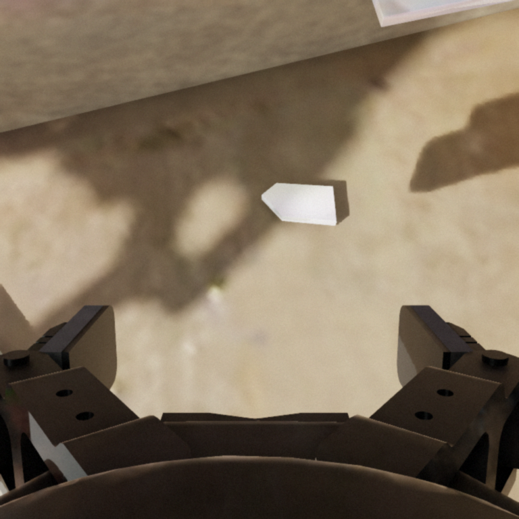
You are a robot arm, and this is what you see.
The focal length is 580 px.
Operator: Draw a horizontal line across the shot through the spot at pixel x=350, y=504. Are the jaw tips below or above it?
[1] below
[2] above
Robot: 2
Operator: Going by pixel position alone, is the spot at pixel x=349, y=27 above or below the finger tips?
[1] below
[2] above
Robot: 2
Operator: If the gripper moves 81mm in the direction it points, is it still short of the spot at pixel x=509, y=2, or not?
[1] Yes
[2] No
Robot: 1
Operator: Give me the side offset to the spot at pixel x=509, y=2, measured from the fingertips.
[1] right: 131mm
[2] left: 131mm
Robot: 1
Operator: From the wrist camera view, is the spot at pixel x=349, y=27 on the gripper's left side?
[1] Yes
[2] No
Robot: 2
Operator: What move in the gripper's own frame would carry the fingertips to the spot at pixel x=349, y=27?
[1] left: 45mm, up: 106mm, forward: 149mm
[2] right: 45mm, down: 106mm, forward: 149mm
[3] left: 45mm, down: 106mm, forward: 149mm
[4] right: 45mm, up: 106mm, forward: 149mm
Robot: 4
